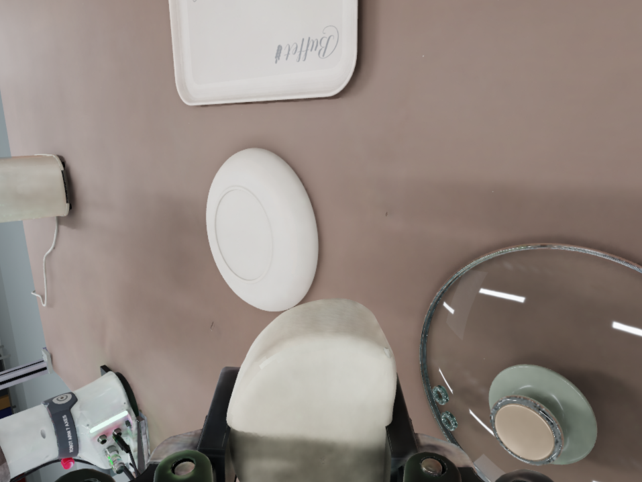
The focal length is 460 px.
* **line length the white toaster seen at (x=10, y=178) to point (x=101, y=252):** 23.0 cm
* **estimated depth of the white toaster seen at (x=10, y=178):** 92.5 cm
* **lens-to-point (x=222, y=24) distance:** 52.9 cm
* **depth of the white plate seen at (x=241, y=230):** 53.2 cm
